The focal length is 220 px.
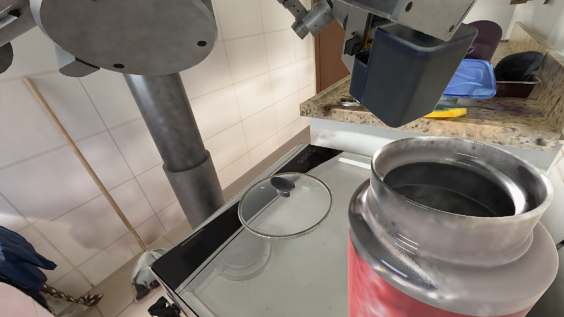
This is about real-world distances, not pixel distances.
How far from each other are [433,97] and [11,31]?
0.42m

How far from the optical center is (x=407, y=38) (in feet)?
0.89

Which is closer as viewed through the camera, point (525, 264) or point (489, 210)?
point (525, 264)

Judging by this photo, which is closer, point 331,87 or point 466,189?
point 466,189

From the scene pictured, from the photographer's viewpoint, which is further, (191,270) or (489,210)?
(191,270)

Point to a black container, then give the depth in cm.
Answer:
[412, 64], 27.0 cm

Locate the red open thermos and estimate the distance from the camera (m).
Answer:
(476, 213), 0.140 m

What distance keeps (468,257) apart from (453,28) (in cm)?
17.5

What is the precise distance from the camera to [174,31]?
0.08 meters

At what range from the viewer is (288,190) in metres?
0.43

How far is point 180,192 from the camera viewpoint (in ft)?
2.45

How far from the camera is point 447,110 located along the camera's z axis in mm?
544

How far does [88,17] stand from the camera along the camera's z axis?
67 millimetres

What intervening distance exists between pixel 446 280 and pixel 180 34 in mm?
139

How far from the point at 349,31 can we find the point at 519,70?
58.7cm

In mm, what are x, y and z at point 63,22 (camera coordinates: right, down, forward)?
(-65, -40, 66)

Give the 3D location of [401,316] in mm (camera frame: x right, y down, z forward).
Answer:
(58, 77, 109)

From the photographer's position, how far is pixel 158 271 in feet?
1.26

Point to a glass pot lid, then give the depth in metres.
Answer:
(274, 212), 0.434 metres
